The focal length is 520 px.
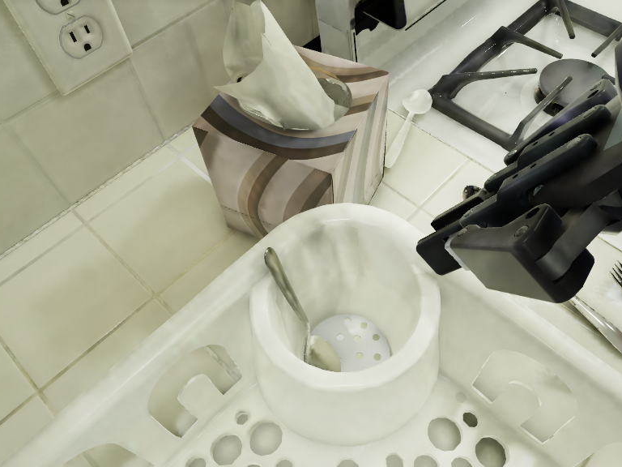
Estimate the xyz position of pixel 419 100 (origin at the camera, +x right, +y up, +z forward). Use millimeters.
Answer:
(120, 147, 566)

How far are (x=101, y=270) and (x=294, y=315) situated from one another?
0.196 meters

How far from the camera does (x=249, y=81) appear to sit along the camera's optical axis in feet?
1.109

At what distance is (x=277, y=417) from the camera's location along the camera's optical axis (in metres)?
0.374

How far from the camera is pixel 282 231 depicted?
0.338 metres

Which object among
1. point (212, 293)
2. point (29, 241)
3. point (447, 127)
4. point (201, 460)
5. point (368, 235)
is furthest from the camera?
point (447, 127)

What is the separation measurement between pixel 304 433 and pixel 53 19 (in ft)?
1.141

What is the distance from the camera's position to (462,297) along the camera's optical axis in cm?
31.0

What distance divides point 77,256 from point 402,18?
1.233ft

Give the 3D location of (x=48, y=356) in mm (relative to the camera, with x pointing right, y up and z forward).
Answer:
(-209, -98, 427)

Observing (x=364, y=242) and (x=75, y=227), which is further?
(x=75, y=227)

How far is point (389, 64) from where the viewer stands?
0.590 m

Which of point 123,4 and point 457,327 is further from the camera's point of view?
point 123,4

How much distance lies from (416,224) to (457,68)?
0.231 metres

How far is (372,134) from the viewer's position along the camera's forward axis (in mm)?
405

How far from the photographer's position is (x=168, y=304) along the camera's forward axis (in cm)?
44.4

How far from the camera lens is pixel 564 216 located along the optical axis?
175 millimetres
